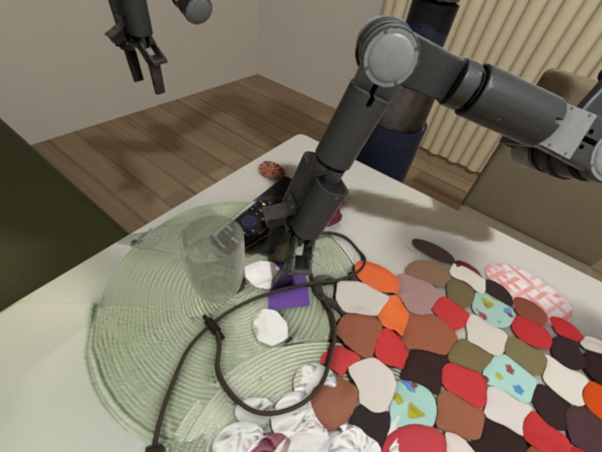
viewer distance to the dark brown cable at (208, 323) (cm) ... 42.9
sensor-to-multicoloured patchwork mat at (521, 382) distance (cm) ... 43.0
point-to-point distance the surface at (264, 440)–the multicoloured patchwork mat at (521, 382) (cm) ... 35.4
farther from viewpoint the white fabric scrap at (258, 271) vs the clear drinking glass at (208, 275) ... white fabric scrap
